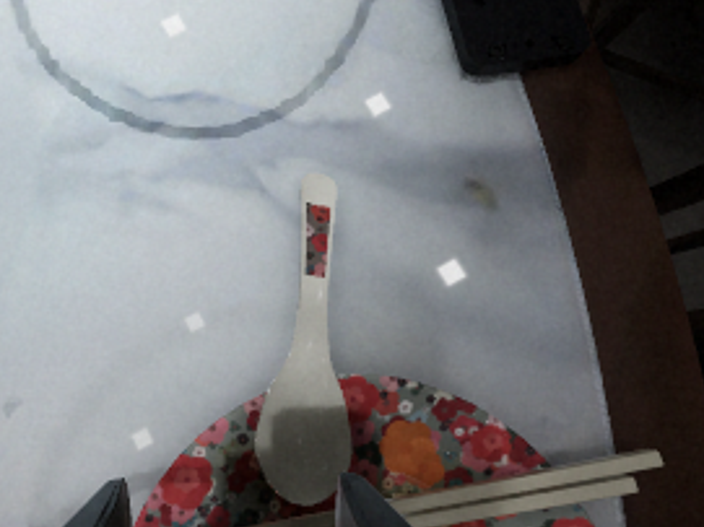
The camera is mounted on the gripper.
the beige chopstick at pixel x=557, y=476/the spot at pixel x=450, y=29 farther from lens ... the spot at pixel x=450, y=29
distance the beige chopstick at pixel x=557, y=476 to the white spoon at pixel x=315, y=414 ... 10.3 cm
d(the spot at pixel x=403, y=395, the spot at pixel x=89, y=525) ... 17.6 cm
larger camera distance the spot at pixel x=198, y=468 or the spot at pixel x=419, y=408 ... the spot at pixel x=419, y=408
